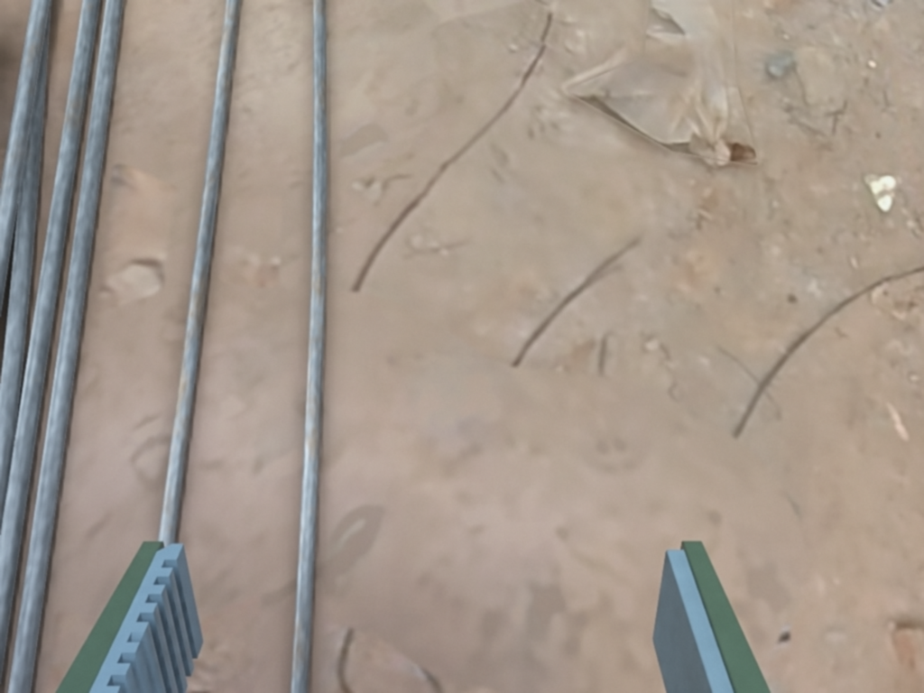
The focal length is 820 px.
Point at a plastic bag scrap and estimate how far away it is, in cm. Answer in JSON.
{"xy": [684, 38], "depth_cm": 50.8}
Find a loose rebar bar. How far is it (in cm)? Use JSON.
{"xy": [87, 207], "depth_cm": 46.3}
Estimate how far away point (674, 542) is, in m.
0.420
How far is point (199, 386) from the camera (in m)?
0.443
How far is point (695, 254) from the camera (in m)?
0.466
